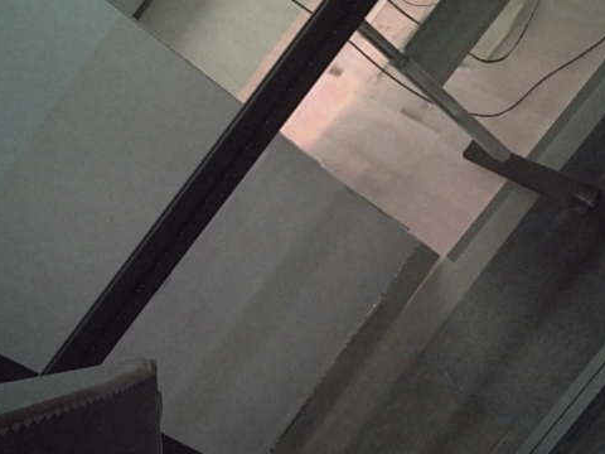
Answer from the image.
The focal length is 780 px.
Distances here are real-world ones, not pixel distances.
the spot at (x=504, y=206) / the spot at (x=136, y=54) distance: 0.90 meters
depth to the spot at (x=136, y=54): 1.54 meters
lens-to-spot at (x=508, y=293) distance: 1.66 meters
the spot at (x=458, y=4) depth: 1.73 meters
